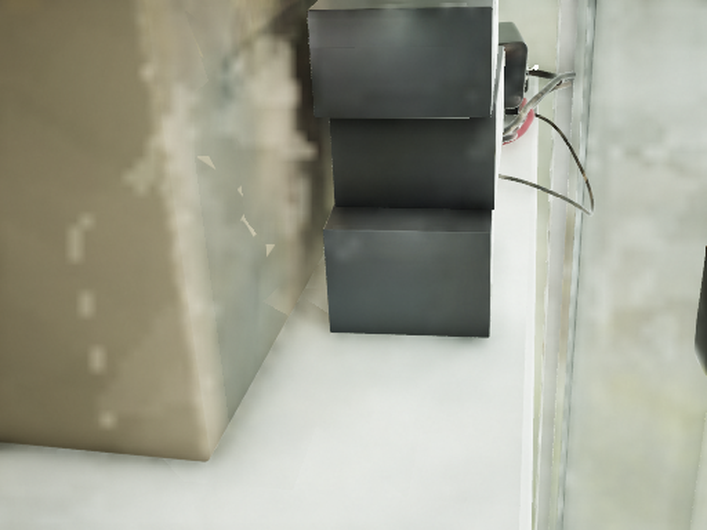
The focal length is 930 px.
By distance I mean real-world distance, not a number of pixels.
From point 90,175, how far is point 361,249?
14.2 cm

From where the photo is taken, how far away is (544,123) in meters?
0.863

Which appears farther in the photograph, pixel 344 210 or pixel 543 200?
pixel 543 200

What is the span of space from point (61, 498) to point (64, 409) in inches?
1.34

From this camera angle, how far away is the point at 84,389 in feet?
1.140

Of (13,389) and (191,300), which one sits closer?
(191,300)

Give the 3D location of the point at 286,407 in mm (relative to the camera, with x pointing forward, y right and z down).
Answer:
(384, -27, 59)

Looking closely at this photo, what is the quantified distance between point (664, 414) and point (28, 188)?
0.697 metres

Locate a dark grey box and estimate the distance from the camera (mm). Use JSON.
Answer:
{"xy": [363, 282], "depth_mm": 422}

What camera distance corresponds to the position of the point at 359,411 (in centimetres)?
37.9

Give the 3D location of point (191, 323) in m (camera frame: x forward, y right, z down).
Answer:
(0.327, -0.057, 0.021)

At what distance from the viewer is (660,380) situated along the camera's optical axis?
854 millimetres

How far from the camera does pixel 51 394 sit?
352 mm

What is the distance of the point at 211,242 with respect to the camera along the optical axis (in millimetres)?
343

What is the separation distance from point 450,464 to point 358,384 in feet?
0.217

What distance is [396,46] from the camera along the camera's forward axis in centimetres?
37.6

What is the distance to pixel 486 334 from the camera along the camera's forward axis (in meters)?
0.424

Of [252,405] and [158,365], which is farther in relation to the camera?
[252,405]
